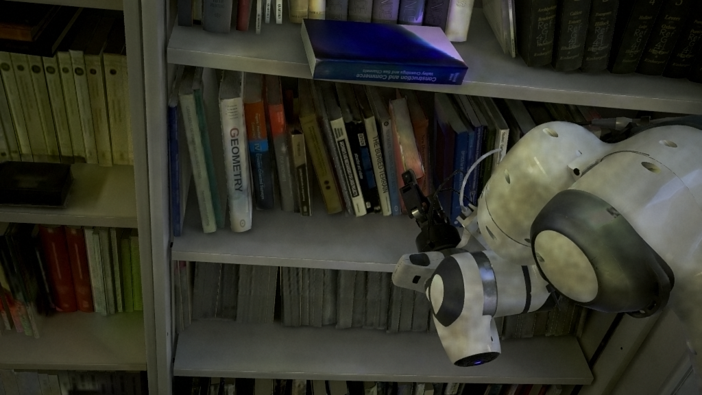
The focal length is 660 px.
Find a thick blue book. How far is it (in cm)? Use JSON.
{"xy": [428, 62], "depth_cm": 96.6}
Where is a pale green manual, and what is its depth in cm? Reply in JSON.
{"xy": [195, 140], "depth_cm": 110.3}
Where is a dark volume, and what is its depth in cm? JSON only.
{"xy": [672, 69], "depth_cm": 111.8}
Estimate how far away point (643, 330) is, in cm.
138.2
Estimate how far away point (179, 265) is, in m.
1.351
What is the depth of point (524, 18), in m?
1.067
